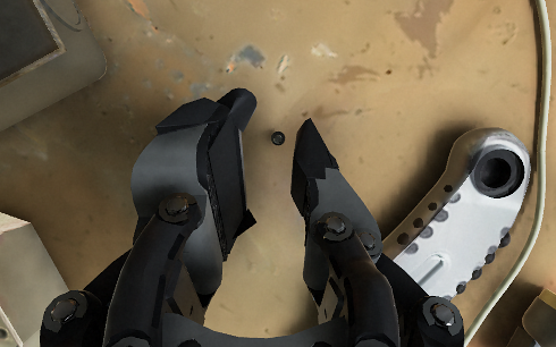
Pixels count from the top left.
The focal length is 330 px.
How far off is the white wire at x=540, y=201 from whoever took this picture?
Roughly 15.1 centimetres from the viewpoint.
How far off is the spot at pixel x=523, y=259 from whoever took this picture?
Roughly 15.1 centimetres from the viewpoint.
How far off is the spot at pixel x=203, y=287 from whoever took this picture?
Roughly 10.4 centimetres from the viewpoint.
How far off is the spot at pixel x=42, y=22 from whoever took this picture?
Roughly 10.4 centimetres from the viewpoint.
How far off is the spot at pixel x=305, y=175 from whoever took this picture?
Roughly 10.6 centimetres from the viewpoint.
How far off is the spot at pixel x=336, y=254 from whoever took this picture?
Roughly 7.8 centimetres from the viewpoint.
